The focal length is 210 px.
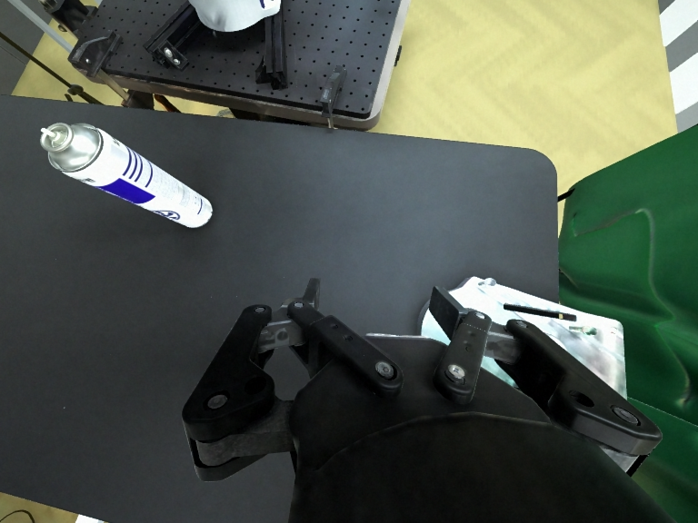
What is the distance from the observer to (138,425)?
0.318m

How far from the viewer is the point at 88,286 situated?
1.194ft

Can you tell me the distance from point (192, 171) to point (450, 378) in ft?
1.693

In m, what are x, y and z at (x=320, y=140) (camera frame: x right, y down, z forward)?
(-0.055, -0.233, 0.395)

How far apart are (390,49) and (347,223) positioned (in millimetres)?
383

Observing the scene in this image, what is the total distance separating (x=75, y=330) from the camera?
0.351 m

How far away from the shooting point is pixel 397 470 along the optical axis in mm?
31

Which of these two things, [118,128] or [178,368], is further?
[118,128]

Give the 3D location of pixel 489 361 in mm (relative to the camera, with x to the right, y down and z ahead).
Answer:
(199, 142, 291)

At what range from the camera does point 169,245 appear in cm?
37.1

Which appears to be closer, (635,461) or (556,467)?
(556,467)

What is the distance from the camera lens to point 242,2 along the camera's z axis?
14.26 inches

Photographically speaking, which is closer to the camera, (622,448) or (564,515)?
(564,515)

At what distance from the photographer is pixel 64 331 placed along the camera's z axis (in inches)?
13.82

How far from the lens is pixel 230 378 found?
0.066 metres

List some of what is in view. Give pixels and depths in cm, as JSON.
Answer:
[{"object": "spray can", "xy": [110, 172], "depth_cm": 22.7}]

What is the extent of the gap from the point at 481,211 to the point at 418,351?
35.5 cm

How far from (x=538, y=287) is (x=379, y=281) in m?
0.250
